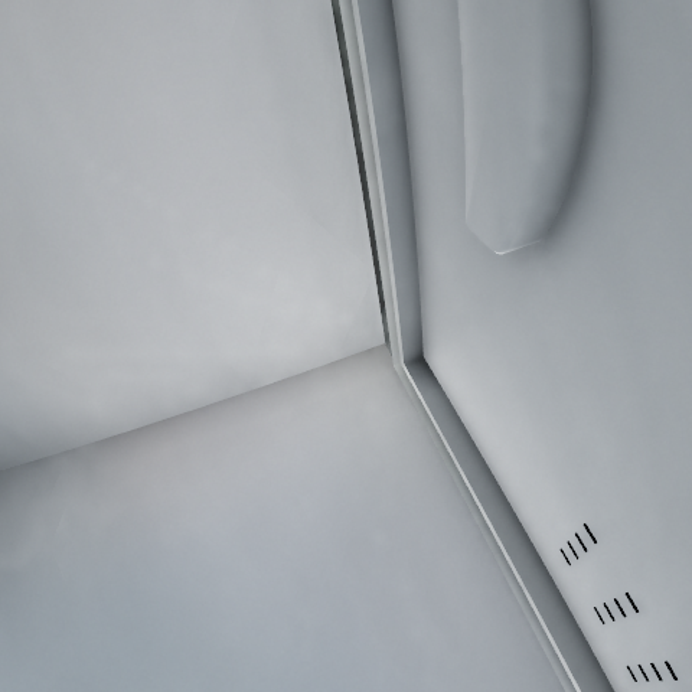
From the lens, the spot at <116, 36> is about 14.6 cm away.
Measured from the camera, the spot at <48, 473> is 30.5 cm away.
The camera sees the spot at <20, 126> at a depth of 15.5 cm.
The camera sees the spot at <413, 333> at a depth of 29.5 cm.
